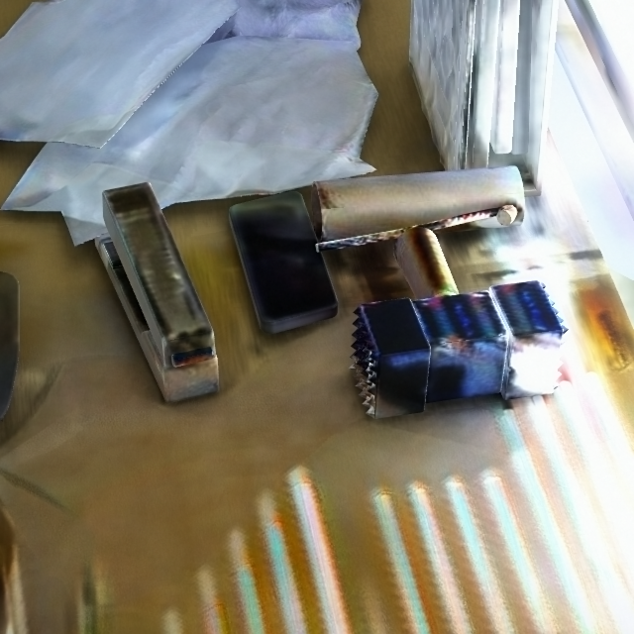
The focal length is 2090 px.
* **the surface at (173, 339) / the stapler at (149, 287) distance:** 40 mm
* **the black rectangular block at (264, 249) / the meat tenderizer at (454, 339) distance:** 163 mm
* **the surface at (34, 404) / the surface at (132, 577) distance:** 141 mm
